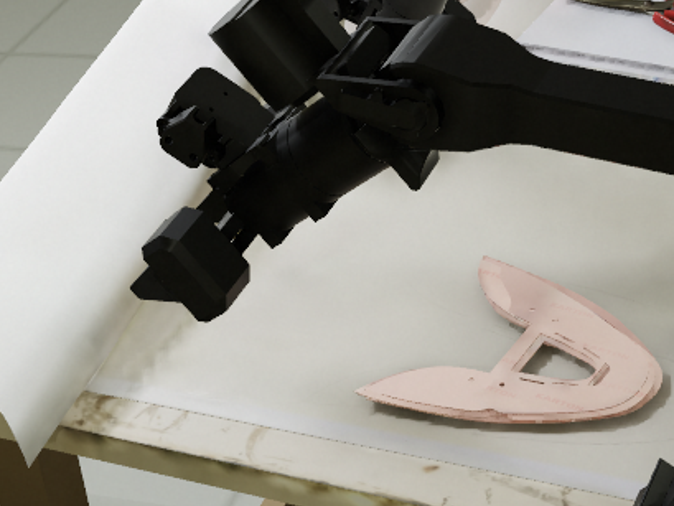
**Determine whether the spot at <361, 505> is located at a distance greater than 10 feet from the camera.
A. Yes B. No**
B

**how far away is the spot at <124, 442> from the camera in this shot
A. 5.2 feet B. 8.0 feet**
A

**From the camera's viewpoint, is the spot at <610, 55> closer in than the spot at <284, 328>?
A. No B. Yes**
A

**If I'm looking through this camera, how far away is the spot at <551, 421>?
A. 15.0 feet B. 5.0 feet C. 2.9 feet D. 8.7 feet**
B

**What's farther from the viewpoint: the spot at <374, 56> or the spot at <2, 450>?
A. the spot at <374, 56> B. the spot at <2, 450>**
B

